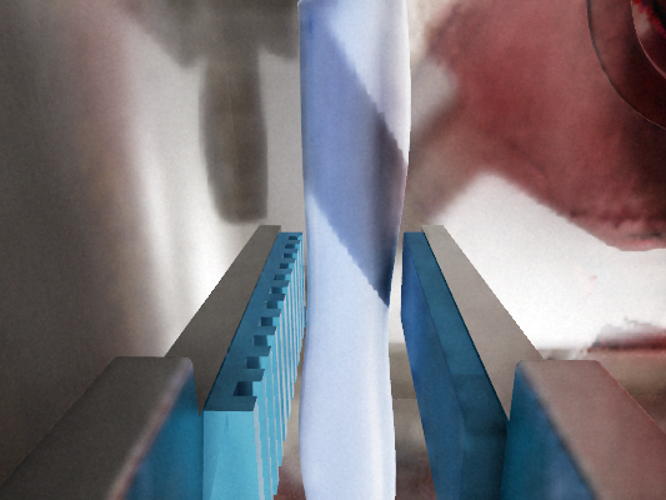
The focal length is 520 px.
[request] Is pixel (33, 323) or the blue handled utensil at (336, 431) the nearer one?
a. pixel (33, 323)
b. the blue handled utensil at (336, 431)
[reply] b. the blue handled utensil at (336, 431)
[request] depth from camera for pixel (330, 348)
a. 9 cm
b. 4 cm
c. 2 cm
[reply] a. 9 cm
[request] Which is nearer to the camera, would you say: pixel (645, 266) or pixel (94, 198)?
a. pixel (645, 266)
b. pixel (94, 198)
[reply] b. pixel (94, 198)
[request] For this image, determine the depth of pixel (477, 165).
a. 44 cm
b. 9 cm
c. 26 cm
d. 15 cm
[reply] d. 15 cm
[request] is pixel (68, 211) closer than 7 cm to the camera
a. No
b. Yes
[reply] a. No
